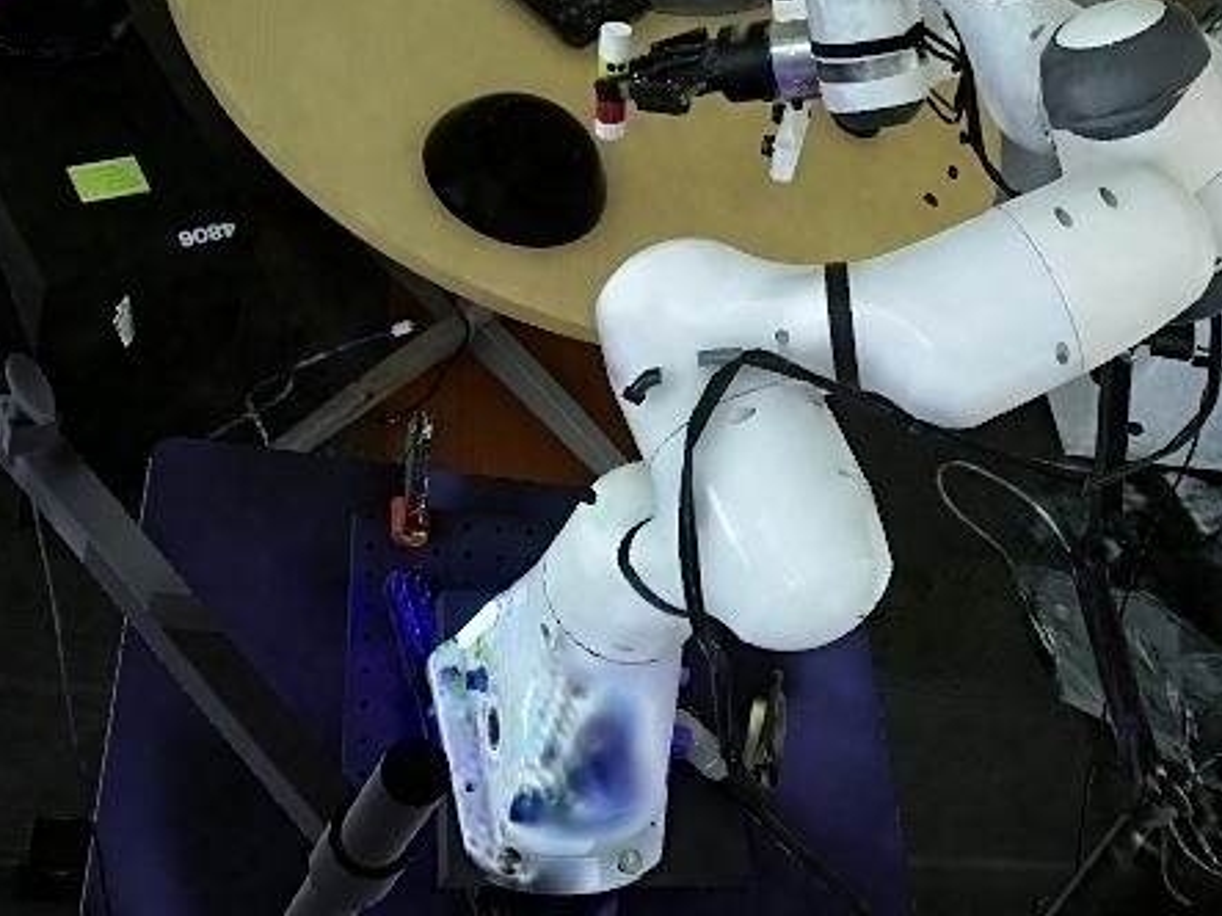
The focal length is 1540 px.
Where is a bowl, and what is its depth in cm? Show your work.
Position in the image: (475, 150)
Endpoints: (433, 125), (603, 210)
Apparent size = √((603 - 433)² + (210 - 125)²) = 190 px
Actual size ≈ 19.4 cm
Depth = focal length × actual size / apparent size = 1540 × 19.4 / 190 = 157.2 cm
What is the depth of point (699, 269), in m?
0.89
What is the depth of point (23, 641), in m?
1.82
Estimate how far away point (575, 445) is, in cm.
227.4
